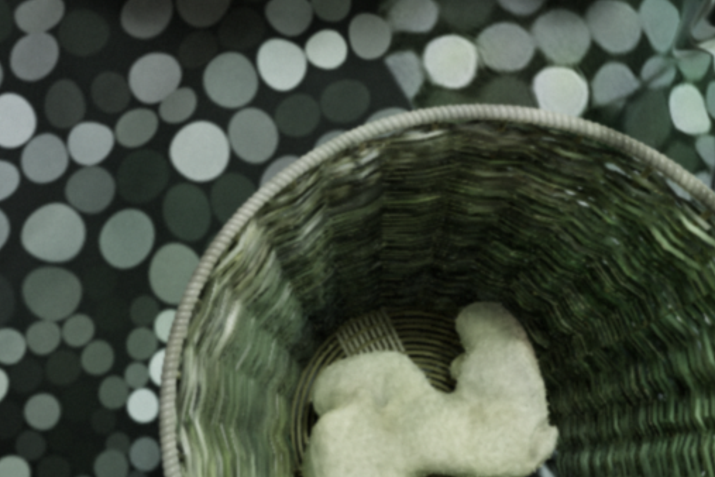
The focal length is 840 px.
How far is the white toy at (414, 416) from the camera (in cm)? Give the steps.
Physical size ≈ 15.5 cm
Endpoints: (303, 452), (541, 377)
Size in pixels = √((541 - 303)² + (452 - 377)²) = 250 px
Distance = focal length · physical size / size in pixels = 840 · 15.5 / 250 = 52.1 cm
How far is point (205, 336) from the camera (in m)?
0.395
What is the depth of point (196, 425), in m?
0.391
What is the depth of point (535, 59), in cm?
64.4
